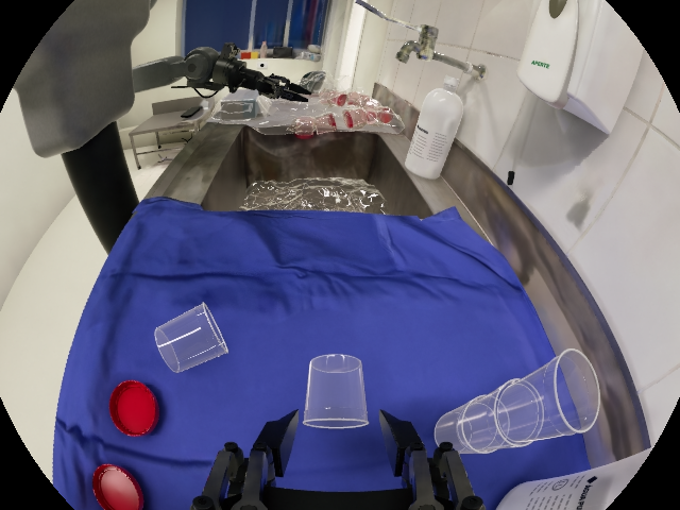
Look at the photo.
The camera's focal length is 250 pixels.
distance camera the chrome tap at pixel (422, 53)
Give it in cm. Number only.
32.6
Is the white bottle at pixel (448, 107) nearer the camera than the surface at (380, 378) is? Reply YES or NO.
NO.
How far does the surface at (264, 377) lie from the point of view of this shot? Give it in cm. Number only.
20.1
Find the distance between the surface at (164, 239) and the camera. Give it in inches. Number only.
11.3
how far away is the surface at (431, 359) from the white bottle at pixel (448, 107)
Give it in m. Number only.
0.439
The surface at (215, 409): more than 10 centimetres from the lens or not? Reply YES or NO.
YES.
